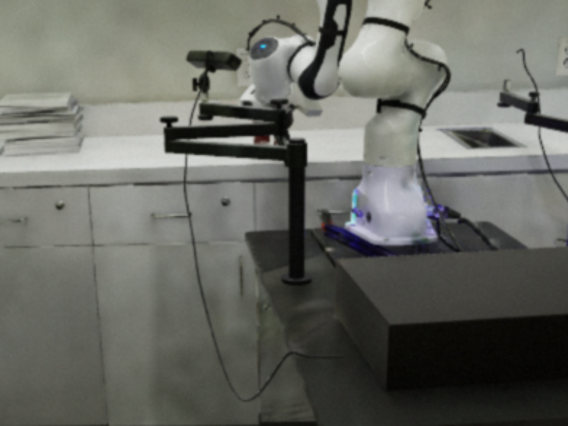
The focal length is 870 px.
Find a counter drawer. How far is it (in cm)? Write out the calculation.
Location: (144, 215)
Opposite edges: (139, 184), (141, 243)
Size in the image = sqrt((141 - 139)^2 + (243 - 184)^2) = 59 px
Actual size ≈ 16.2 cm
Depth = focal length * actual size / size in the image = 870 * 16.2 / 59 = 238.9 cm
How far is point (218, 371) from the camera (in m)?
2.489
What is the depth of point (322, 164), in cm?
229.1
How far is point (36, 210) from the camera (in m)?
2.353
